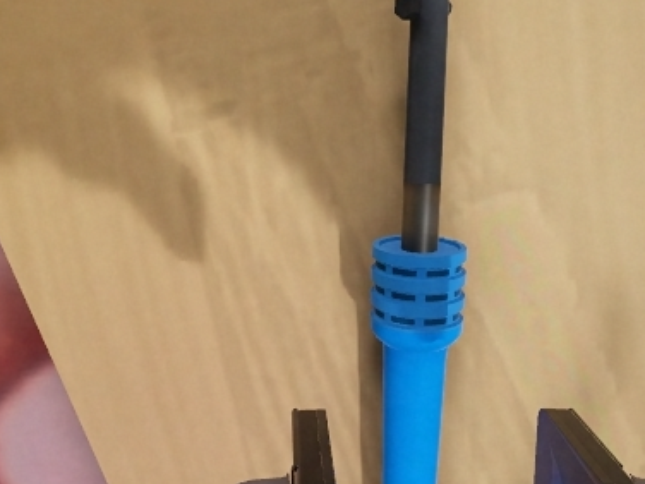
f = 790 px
Q: Let me know the depth of the blue soldering iron near [400, 296].
A: 20 centimeters
B: 52 centimeters
C: 85 centimeters
D: 32 centimeters
A: A
Q: How long would a straight line from the blue soldering iron near [400, 296] to point [455, 375] be?
A: 7 centimeters
B: 4 centimeters
A: B
Q: Along the viewing direction, how far away is point [546, 170]?
A: 21 centimeters
B: 34 centimeters
A: A
Q: Give me the range from the camera to point [60, 203].
A: 42 centimeters
B: 10 centimeters
C: 85 centimeters
D: 21 centimeters
A: D
Q: Checking: how far is point [289, 232] from my camera right now?
A: 21 centimeters
B: 15 centimeters
A: A
Q: Tell me the distance between point [289, 232] and point [578, 12].
A: 9 centimeters
B: 36 centimeters
C: 18 centimeters
A: A
